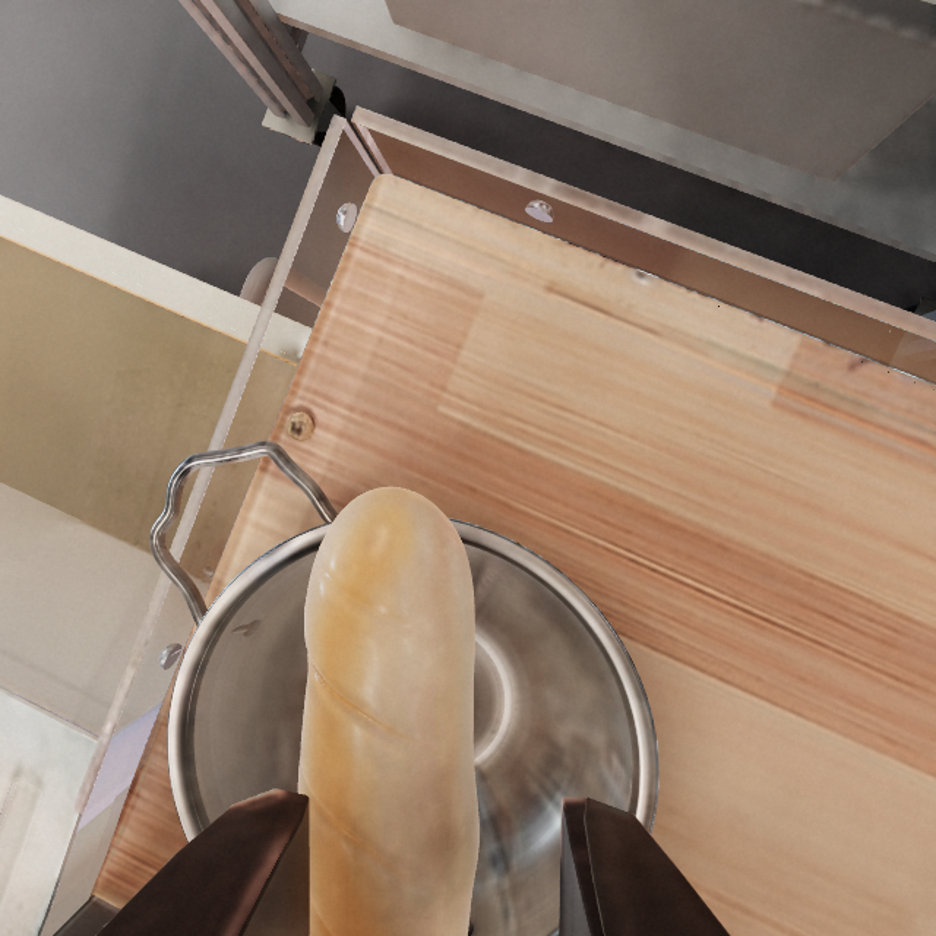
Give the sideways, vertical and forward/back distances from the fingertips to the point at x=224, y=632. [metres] left 0.044 m; up 0.020 m; forward 0.041 m
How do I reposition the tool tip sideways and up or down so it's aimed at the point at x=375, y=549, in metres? left 0.008 m; up 0.043 m
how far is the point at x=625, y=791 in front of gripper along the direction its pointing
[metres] about 0.034 m
